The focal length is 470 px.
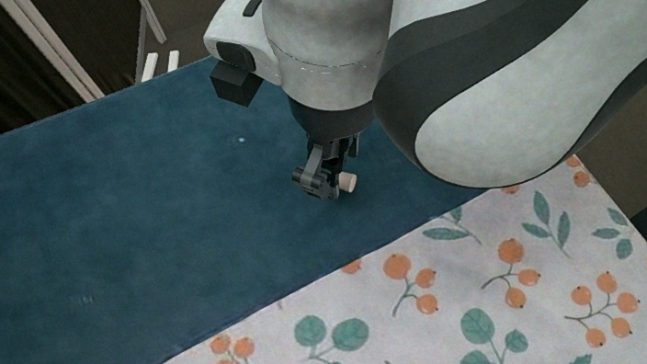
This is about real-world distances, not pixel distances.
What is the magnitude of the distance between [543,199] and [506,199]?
0.041 meters

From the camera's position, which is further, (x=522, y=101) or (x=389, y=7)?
(x=389, y=7)

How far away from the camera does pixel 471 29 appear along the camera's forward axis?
16.1cm

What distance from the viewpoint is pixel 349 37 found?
273 mm

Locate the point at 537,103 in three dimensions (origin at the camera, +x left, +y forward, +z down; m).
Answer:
(-0.078, 0.166, -0.029)

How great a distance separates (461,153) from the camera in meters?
0.190

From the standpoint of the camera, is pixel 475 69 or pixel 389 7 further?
pixel 389 7

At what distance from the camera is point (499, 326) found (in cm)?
44.4

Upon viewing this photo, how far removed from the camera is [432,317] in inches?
17.75

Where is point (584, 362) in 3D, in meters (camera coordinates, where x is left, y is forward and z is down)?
(-0.252, 0.422, 0.174)

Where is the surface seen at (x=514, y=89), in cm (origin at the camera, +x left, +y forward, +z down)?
(-6.8, 16.4, -3.3)

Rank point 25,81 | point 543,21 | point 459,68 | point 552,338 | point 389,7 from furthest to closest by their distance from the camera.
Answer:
point 25,81 > point 552,338 > point 389,7 > point 459,68 > point 543,21

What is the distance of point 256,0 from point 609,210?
425 millimetres

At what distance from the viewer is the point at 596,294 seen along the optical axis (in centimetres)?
45.3

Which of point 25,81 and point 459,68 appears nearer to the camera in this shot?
point 459,68

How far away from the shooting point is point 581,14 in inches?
5.58

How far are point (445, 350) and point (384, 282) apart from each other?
3.50 inches

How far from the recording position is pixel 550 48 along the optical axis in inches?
5.98

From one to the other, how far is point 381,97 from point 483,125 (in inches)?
1.85

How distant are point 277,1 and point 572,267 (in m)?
0.397

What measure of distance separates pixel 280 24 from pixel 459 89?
5.65 inches

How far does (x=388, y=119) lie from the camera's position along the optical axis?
0.207m

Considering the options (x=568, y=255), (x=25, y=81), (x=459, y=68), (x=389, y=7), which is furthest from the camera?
(x=25, y=81)
